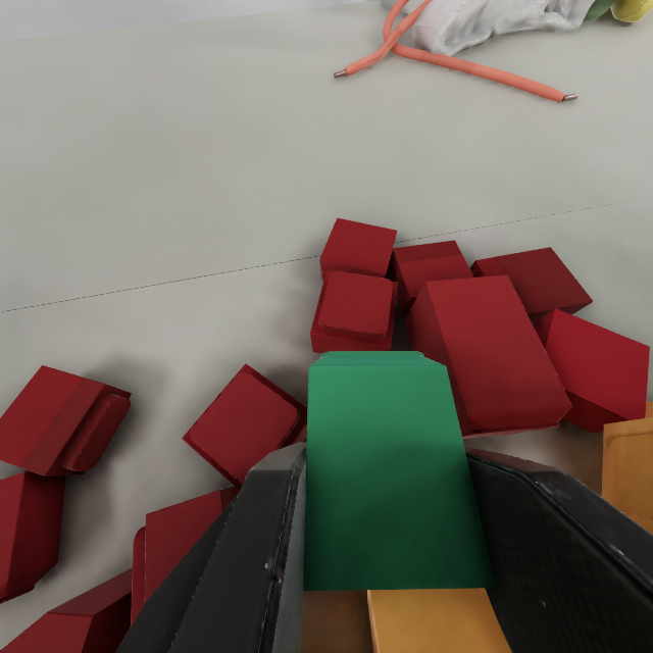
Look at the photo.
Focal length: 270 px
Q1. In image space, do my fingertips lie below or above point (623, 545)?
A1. above

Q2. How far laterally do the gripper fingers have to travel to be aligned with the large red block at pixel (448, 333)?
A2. 1.1in to the right

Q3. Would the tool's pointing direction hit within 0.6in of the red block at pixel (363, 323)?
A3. no

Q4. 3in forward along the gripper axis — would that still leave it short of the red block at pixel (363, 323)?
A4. no

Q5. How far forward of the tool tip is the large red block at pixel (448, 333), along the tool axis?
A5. 0.9in

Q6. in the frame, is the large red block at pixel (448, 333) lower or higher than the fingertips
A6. higher

